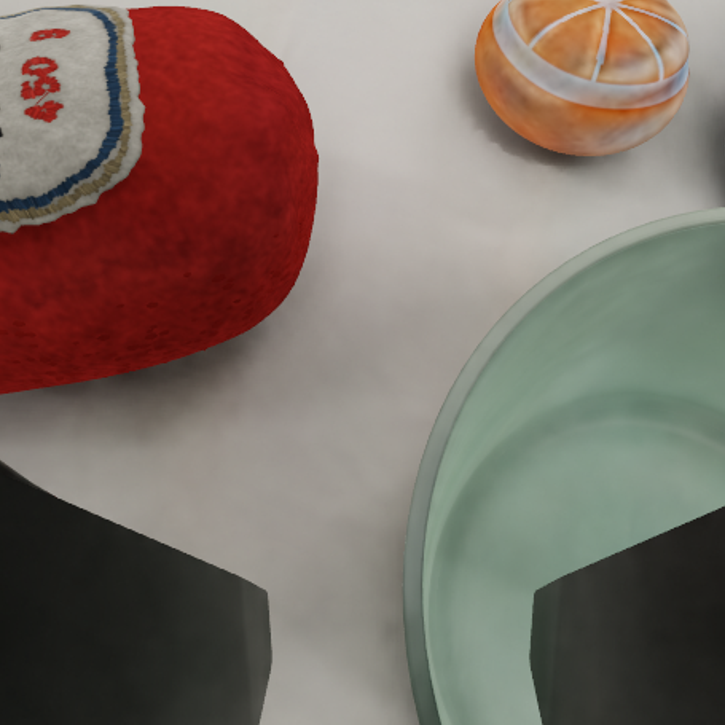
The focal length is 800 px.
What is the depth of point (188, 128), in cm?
14.8
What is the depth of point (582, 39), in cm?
20.0
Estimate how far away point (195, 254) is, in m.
0.153
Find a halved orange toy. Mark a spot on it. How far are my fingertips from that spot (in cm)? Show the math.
Where the fingertips would meet: at (401, 622), depth ≈ 10.4 cm
Halved orange toy: at (599, 97), depth ≈ 20.3 cm
Forward = object depth - fingertip depth = 20.3 - 10.4 = 9.9 cm
Right of the fingertips ≈ 5.0 cm
Down from the fingertips ≈ -9.9 cm
Total distance = √(forward² + right² + down²) = √(9.9² + 5.0² + (-9.9)²) = 14.9 cm
